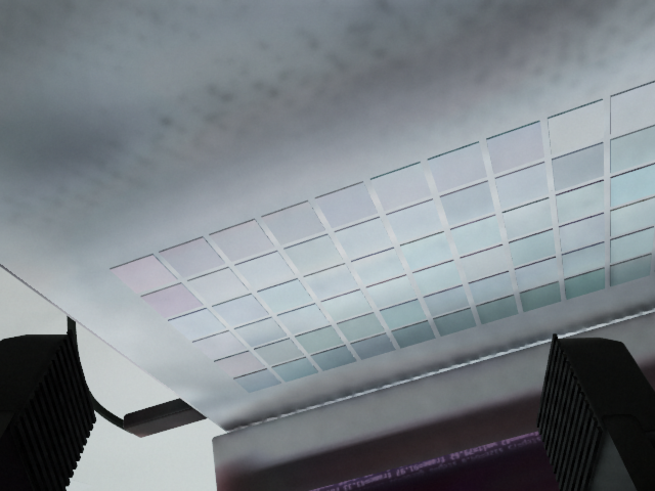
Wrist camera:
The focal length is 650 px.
(1) For this photo, is point 525,159 or point 440,383 closer to the camera?
Solution: point 525,159
(2) For this photo, is point 457,242 or point 335,41 closer to the camera?
Solution: point 335,41
(3) For this photo, is point 275,87 or point 607,376 closer to the camera?
Solution: point 607,376
(4) If I'm looking through this camera, how far away is point 436,107 (inches)? Number only.
Solution: 7.1
